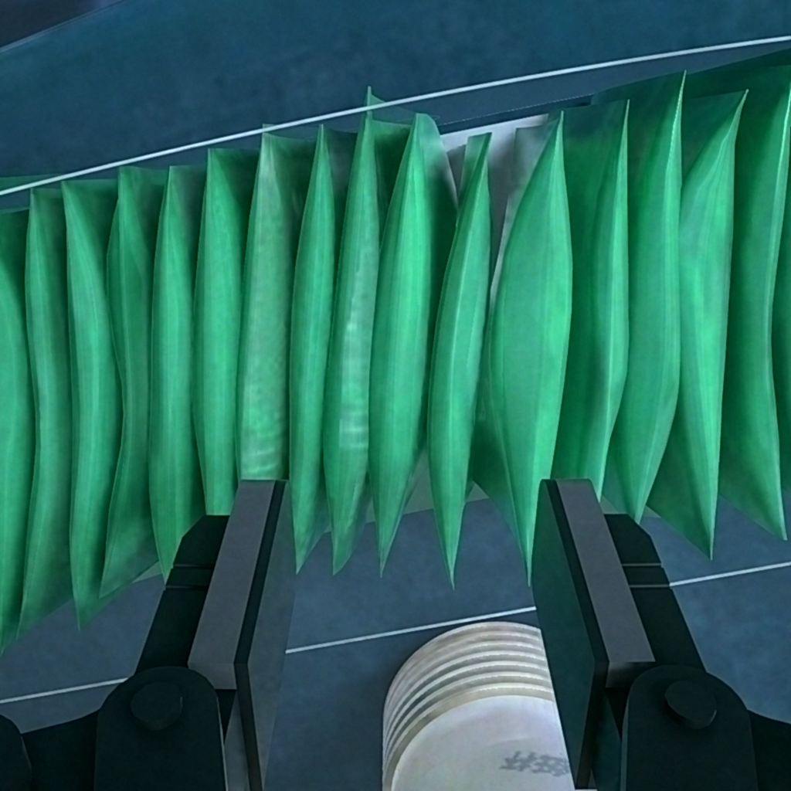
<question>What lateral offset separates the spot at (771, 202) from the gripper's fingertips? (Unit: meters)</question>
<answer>Best guess: 0.068 m to the right.</answer>
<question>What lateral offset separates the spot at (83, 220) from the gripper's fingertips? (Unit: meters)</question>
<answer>Best guess: 0.062 m to the left.</answer>
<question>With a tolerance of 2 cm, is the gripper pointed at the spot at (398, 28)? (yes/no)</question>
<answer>No.</answer>
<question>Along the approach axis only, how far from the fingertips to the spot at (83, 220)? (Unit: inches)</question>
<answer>2.5 in in the pointing direction.</answer>
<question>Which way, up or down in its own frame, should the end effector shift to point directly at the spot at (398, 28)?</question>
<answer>It's up.</answer>
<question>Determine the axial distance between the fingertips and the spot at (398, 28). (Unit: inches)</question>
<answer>Approximately 6.1 in.</answer>
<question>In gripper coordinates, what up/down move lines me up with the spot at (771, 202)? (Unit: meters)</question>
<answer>Move the gripper 0.032 m up.</answer>
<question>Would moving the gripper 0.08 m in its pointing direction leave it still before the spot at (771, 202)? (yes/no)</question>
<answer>No.</answer>
